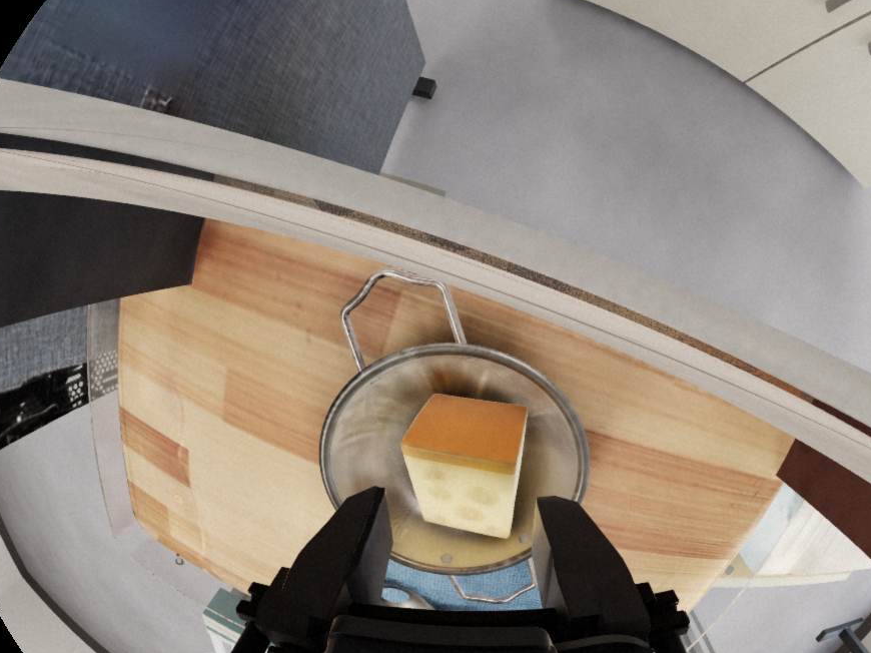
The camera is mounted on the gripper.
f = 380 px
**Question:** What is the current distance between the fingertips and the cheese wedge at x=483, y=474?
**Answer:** The gap is 0.017 m.

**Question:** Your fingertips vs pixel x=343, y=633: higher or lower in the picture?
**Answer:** In the picture, the fingertips appear higher than pixel x=343, y=633.

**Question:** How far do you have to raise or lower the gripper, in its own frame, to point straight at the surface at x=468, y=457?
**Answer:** Move 0.018 m up.

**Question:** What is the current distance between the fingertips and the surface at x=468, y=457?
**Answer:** The gap is 0.021 m.

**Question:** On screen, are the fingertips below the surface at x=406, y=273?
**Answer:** Yes.

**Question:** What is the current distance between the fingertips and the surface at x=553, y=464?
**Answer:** The gap is 0.050 m.

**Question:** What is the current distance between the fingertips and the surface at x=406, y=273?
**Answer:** The gap is 0.077 m.

